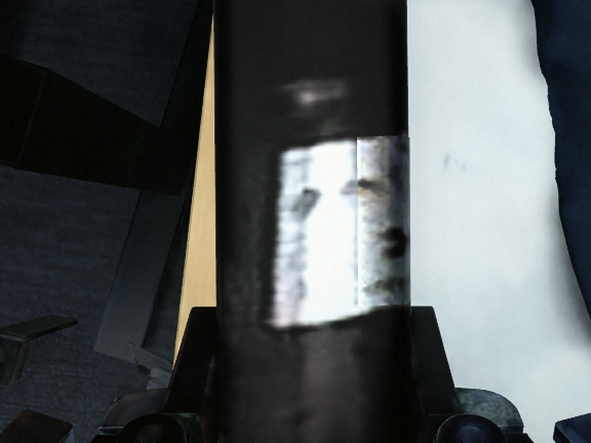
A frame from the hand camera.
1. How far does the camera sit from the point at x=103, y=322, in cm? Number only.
109.2
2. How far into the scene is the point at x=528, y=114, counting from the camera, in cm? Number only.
21.7
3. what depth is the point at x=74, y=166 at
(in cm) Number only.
64.0
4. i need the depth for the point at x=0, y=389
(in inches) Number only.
44.9
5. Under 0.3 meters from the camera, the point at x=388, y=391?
yes
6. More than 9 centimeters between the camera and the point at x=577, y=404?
yes
